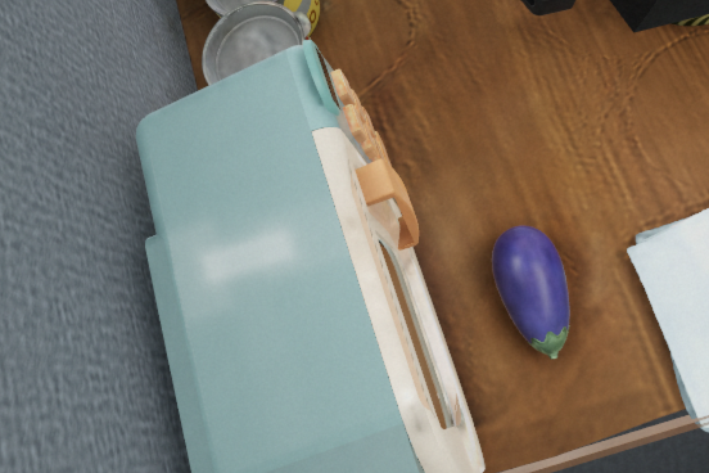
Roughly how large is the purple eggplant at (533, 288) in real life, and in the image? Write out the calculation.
Real size ≈ 7.6 cm
Opposite edges: (513, 227), (557, 358)
Apparent size = √((557 - 513)² + (358 - 227)²) = 138 px
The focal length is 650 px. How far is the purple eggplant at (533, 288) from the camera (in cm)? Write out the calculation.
Depth = focal length × real size / apparent size = 650 × 7.6 / 138 = 35.8 cm
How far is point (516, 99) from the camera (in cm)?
42.2
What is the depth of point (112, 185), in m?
0.335
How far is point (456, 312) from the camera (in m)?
0.396
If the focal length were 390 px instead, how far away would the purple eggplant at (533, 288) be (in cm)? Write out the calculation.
Depth = focal length × real size / apparent size = 390 × 7.6 / 138 = 21.5 cm
